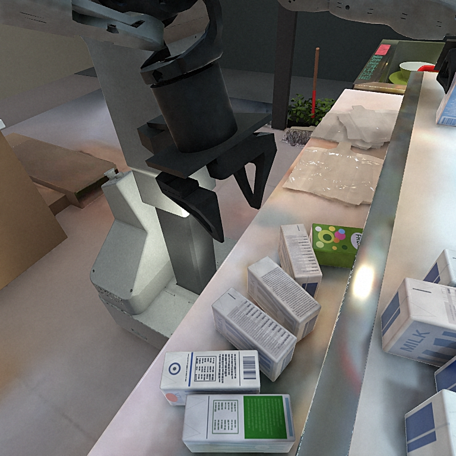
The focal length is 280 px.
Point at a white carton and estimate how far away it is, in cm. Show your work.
Location: (252, 326)
Opposite edges: (218, 298), (288, 363)
Apparent size = sqrt((288 - 218)^2 + (363 - 298)^2) = 96 px
Actual size ≈ 11.5 cm
Distance = focal length * actual size / apparent size = 280 * 11.5 / 96 = 33.5 cm
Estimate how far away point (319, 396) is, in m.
0.231
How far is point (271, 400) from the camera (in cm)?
28.0
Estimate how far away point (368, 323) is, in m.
0.274
